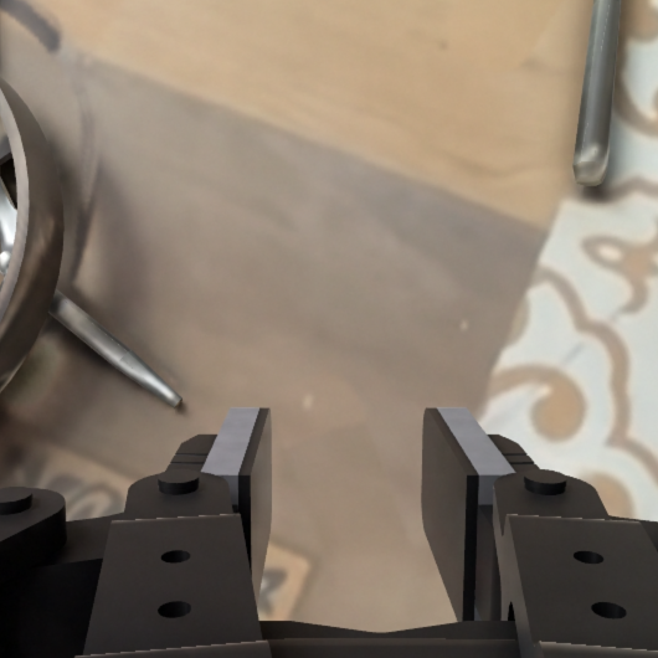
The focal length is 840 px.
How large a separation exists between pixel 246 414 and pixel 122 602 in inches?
2.93

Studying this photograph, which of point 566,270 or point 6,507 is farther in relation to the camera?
point 566,270

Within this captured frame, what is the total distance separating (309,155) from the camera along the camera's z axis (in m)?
0.271

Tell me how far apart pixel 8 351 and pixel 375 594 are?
12.8cm

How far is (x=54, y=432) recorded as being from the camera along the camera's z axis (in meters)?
0.260

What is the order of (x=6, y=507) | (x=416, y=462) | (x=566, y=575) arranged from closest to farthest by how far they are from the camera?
(x=566, y=575) → (x=6, y=507) → (x=416, y=462)

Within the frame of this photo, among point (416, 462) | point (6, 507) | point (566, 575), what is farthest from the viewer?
point (416, 462)

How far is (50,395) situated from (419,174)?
0.136 metres

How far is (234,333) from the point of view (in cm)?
26.2

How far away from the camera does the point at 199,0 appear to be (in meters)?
0.283

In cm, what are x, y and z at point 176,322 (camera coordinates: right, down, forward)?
(-4.8, -0.2, 26.4)

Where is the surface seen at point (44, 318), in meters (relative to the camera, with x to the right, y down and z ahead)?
(-0.087, -0.003, 0.252)

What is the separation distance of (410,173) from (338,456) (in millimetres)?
93

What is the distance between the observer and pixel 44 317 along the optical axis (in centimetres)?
25.2

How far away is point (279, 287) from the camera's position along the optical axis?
0.866 feet

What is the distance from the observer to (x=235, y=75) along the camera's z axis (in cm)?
27.8

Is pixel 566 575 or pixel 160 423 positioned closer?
pixel 566 575

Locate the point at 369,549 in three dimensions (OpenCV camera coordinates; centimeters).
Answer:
(1.2, 6.5, 24.8)

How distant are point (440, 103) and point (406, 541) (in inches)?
5.46

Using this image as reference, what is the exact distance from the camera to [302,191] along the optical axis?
0.269 m

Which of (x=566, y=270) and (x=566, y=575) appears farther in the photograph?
(x=566, y=270)

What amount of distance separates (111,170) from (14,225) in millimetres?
36

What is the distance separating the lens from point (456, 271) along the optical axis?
0.261 meters
